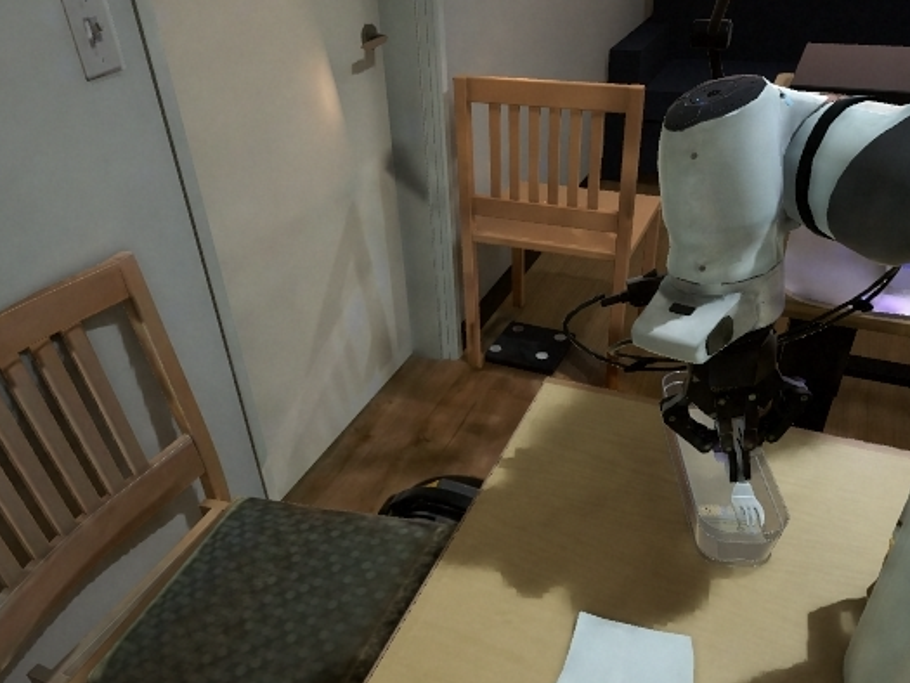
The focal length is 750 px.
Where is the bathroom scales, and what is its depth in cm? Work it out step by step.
Location: (510, 344)
Endpoints: (496, 340), (565, 355)
Apparent size = √((565 − 496)² + (355 − 340)²) = 71 px
True size ≈ 23.3 cm
Depth = focal length × true size / apparent size = 750 × 23.3 / 71 = 246.1 cm
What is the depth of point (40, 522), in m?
1.077
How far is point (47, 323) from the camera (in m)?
1.005
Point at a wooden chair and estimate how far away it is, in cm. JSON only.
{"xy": [522, 208], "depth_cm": 199.6}
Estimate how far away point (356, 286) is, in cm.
201.5
